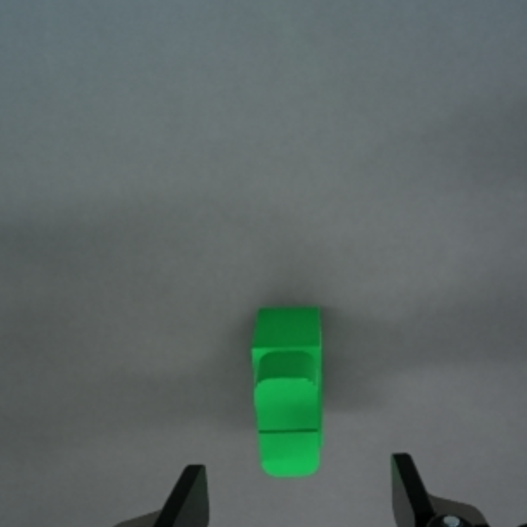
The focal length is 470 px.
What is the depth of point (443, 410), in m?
0.278
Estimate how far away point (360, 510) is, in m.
0.323
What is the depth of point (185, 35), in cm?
18.0
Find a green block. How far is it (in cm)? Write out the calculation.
Location: (284, 355)
Edge pixels: (286, 307), (289, 476)
Size in pixels = √((289 - 286)² + (476 - 307)²) = 169 px
True size ≈ 8.1 cm
Depth = focal length · true size / size in pixels = 470 · 8.1 / 169 = 22.5 cm
